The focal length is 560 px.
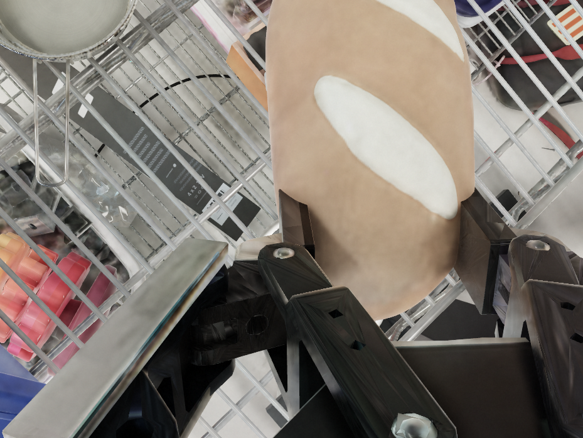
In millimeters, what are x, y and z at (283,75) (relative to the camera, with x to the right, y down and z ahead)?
(-2, -43, 165)

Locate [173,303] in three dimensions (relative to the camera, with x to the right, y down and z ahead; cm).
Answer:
(-2.2, 1.5, 10.2)

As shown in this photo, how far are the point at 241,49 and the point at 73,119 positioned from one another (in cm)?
26.8

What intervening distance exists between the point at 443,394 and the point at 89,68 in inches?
12.33

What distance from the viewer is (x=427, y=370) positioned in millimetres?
95

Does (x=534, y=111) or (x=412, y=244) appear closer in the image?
(x=412, y=244)

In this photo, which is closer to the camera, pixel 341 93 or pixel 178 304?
pixel 178 304

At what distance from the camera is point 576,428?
0.07 metres

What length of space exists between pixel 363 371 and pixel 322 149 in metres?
0.08

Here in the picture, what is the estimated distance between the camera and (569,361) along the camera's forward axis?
0.284ft

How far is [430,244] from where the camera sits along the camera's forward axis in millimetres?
152

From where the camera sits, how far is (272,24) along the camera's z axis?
0.17 m

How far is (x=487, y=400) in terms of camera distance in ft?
0.29

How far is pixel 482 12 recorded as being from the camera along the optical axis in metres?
0.38

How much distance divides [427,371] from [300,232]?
0.05m

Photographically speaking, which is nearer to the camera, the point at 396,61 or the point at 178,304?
the point at 178,304

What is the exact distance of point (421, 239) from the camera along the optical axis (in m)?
0.15
